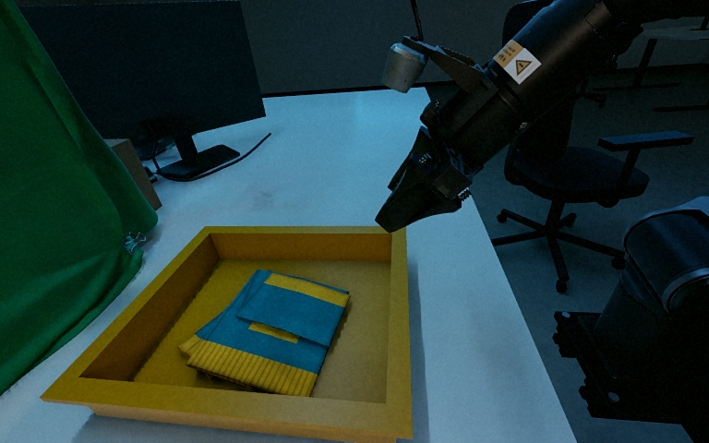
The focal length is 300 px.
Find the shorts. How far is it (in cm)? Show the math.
Position in the image: (281, 342)
Edge pixels: (244, 386), (278, 273)
Apparent size = √((278 − 244)² + (386 − 273)²) = 118 px
Actual size ≈ 15.7 cm
Depth = focal length × actual size / apparent size = 300 × 15.7 / 118 = 39.9 cm
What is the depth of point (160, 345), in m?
0.403
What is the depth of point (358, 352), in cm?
37.1
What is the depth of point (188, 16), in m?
0.899
